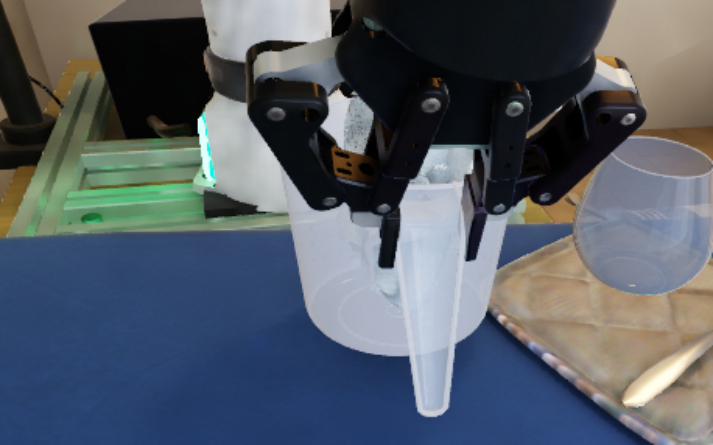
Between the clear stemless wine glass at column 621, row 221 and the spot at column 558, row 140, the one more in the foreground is the spot at column 558, row 140.
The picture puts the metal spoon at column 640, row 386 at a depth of 0.350 meters.
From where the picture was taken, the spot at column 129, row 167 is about 0.867 meters away.
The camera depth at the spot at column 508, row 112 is 0.217 meters.
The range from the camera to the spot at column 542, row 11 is 0.163 meters.
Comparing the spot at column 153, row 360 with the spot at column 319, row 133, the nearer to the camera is the spot at column 319, row 133.
